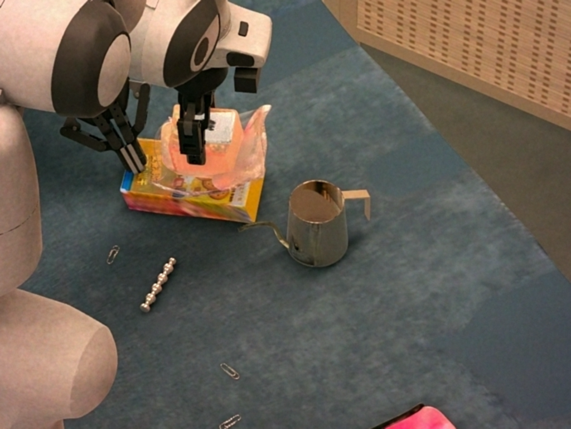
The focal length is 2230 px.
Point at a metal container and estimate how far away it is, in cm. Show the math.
Location: (321, 236)
Edge pixels: (291, 194), (337, 260)
Size in pixels = √((337 - 291)² + (260 - 194)²) = 80 px
Real size ≈ 9.9 cm
Distance from the camera = focal length · real size / size in pixels = 2230 · 9.9 / 80 = 276.0 cm
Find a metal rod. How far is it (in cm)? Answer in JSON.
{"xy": [163, 276], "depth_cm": 264.7}
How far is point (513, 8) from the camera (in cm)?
354.5
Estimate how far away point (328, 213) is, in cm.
269.4
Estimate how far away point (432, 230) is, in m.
2.697
